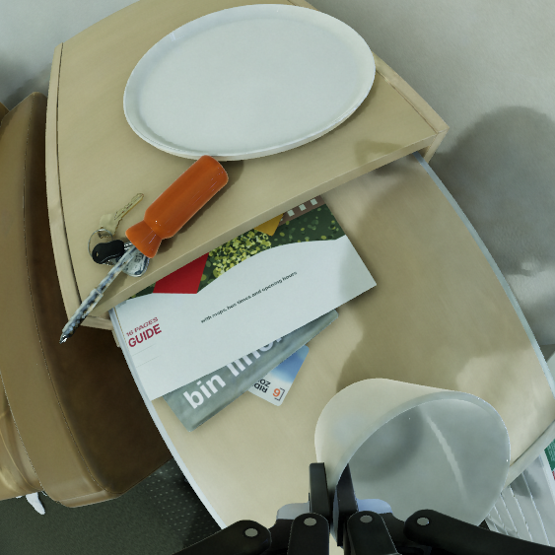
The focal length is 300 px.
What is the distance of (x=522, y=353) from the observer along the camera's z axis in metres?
0.217

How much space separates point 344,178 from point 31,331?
362mm

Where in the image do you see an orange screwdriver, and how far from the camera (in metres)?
(177, 195), 0.205 metres

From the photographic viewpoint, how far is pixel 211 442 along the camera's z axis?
22.4 cm

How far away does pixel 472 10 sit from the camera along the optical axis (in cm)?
18.4

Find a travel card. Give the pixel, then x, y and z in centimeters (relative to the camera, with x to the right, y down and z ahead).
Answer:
(282, 374), at (0.3, 7.6, 23.2)

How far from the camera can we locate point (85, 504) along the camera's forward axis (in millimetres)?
227

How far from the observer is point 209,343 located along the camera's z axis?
0.236 metres

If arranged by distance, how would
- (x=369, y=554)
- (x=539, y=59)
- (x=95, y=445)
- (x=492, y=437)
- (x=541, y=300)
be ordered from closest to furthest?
(x=369, y=554), (x=492, y=437), (x=539, y=59), (x=95, y=445), (x=541, y=300)

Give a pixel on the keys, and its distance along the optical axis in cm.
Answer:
[108, 222], 23.6 cm

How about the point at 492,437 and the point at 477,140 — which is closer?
the point at 492,437

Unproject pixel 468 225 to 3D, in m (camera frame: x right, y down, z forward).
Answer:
(0.186, -0.050, 0.251)

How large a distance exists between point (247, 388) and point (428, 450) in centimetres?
14.2

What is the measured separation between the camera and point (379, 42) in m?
0.353

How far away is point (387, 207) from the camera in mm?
261

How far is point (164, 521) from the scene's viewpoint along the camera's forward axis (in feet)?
2.641

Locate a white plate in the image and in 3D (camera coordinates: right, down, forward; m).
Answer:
(302,90), at (0.020, -0.177, 0.249)

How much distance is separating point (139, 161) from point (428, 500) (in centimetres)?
34.6

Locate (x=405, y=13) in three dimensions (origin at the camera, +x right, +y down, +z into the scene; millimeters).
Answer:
(162, -353, 268)

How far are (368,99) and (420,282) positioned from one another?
0.183 metres

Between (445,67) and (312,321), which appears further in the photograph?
(445,67)
